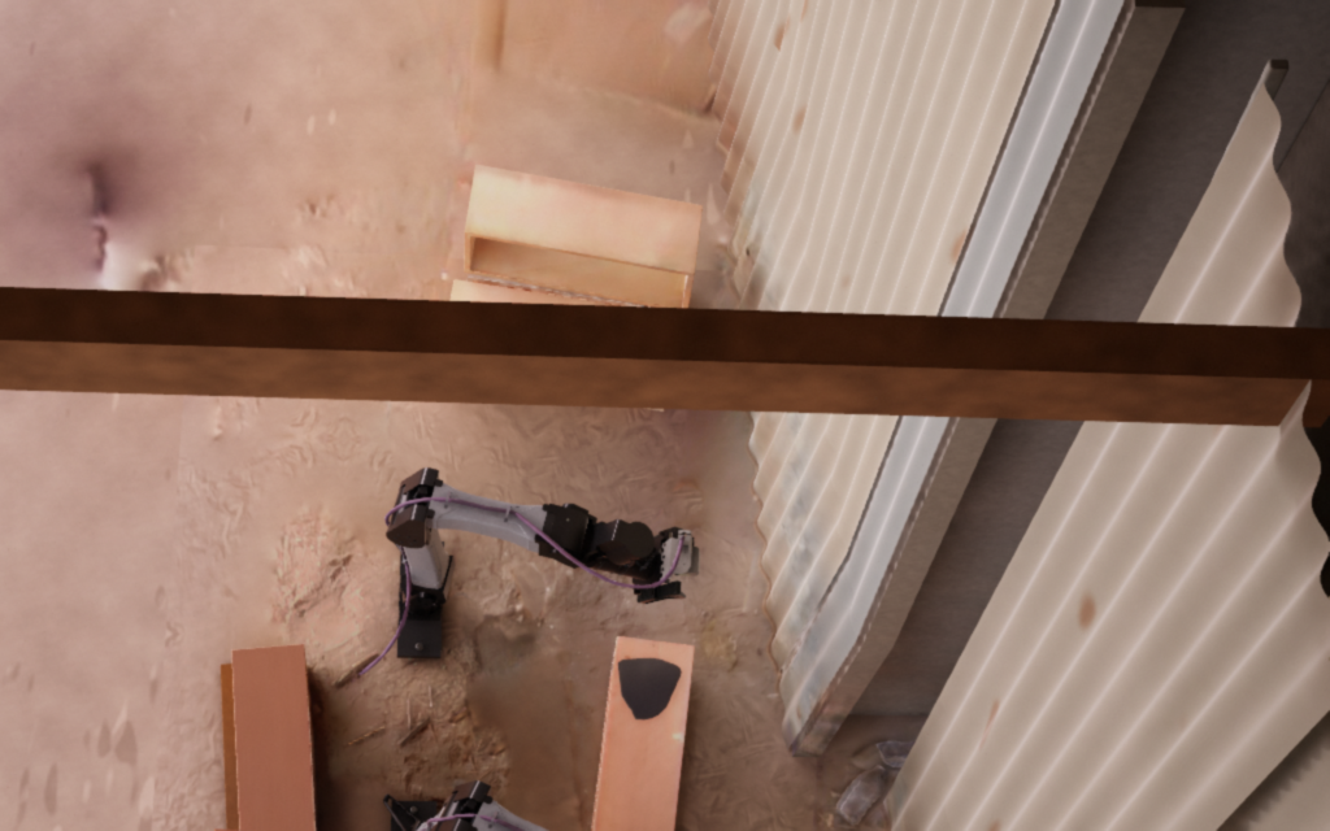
**How wide is the open wooden box at (660, 236), in centimetres? Round it. Don't use digits.**
Twenty centimetres

**How much does the open wooden box at (660, 236) measure along its longest side, in centimetres? Round it. Don't use digits.**
Thirty-nine centimetres

**Distance from the open wooden box at (660, 236) to the wooden box at (290, 795), in centimetres? Round it. Don't use digits.**
One hundred twelve centimetres

